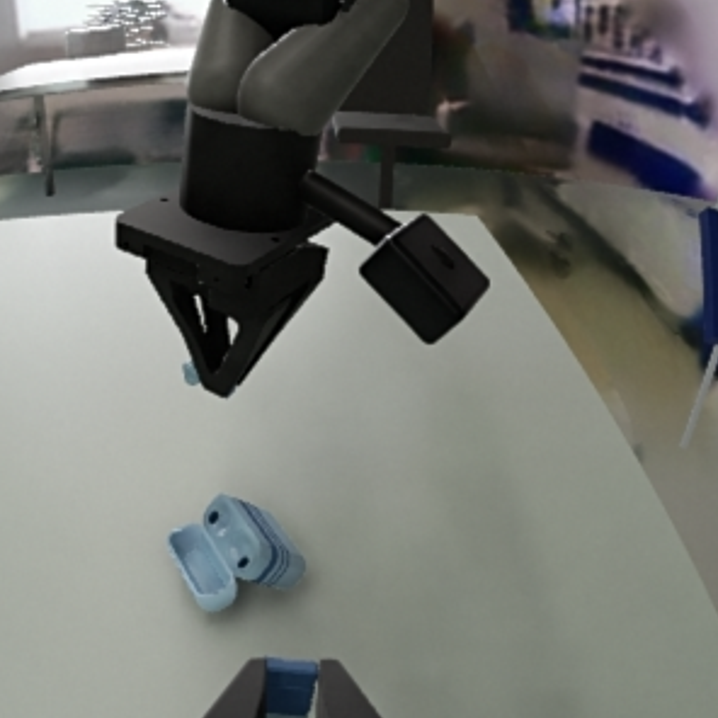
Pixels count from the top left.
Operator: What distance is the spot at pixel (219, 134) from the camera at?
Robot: Approximately 260 millimetres
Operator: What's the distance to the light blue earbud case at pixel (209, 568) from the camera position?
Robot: Approximately 309 millimetres
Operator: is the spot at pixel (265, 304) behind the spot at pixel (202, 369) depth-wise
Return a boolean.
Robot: False
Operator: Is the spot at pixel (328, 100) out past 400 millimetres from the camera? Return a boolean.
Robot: False
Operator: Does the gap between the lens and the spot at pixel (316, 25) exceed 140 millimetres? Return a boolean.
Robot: True
